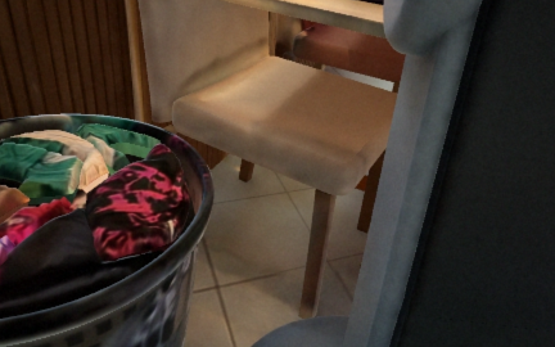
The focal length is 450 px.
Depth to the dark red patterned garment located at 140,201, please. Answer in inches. Approximately 23.3 inches
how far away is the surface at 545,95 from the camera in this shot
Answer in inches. Approximately 12.9 inches
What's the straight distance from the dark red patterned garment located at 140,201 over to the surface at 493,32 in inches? Approximately 18.0 inches
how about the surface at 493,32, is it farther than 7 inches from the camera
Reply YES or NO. YES
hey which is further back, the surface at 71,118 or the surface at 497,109 The surface at 71,118
